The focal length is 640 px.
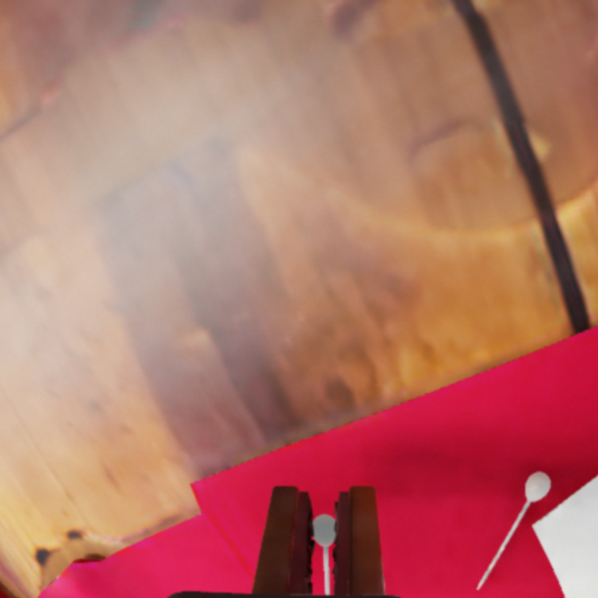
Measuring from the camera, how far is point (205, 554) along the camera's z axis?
16.4 centimetres

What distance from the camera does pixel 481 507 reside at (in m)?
0.148

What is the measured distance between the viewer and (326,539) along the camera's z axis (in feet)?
0.415

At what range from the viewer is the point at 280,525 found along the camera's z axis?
0.116 m

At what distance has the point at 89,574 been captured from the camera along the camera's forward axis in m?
0.168

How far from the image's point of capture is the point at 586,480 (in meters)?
0.142

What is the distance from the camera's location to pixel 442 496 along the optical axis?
0.149m

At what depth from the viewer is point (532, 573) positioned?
15.2cm
